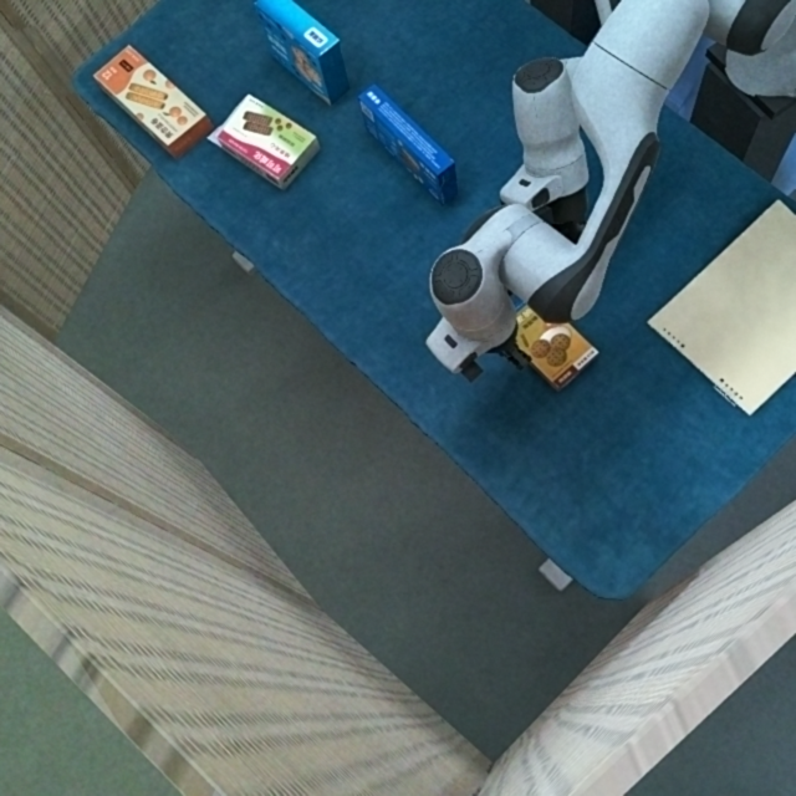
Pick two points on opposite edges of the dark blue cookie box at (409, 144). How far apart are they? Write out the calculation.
Physical size ≈ 23.6 cm
Opposite edges: (359, 95), (458, 193)
Apparent size = √((458 - 359)² + (193 - 95)²) = 139 px
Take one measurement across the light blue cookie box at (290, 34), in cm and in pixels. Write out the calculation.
Physical size ≈ 21.0 cm
Opposite edges: (254, 4), (349, 84)
Apparent size = √((349 - 254)² + (84 - 4)²) = 124 px
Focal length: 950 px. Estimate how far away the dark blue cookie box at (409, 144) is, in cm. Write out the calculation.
Distance = focal length × physical size / apparent size = 950 × 23.6 / 139 = 161.3 cm
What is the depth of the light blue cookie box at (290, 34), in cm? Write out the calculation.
Distance = focal length × physical size / apparent size = 950 × 21.0 / 124 = 160.9 cm
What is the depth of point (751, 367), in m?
1.485
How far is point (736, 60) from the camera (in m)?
1.608
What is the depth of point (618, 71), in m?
1.095
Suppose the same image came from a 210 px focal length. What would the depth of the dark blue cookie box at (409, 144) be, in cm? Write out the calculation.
Distance = focal length × physical size / apparent size = 210 × 23.6 / 139 = 35.7 cm
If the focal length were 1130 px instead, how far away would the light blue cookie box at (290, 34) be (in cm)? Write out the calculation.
Distance = focal length × physical size / apparent size = 1130 × 21.0 / 124 = 191.4 cm
